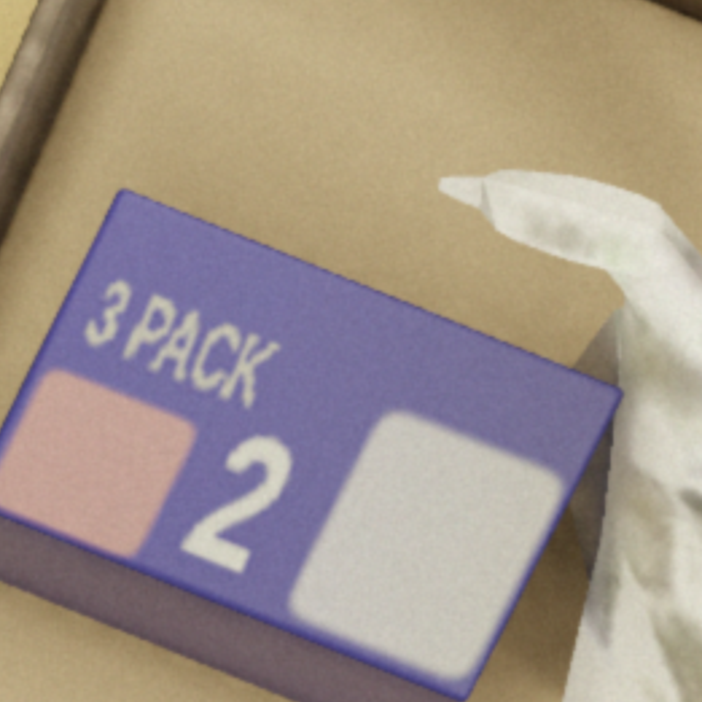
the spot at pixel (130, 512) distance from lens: 4.2 feet
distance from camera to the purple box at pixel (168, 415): 4.2 feet
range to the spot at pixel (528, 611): 4.5 feet
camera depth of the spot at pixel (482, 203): 4.2 feet
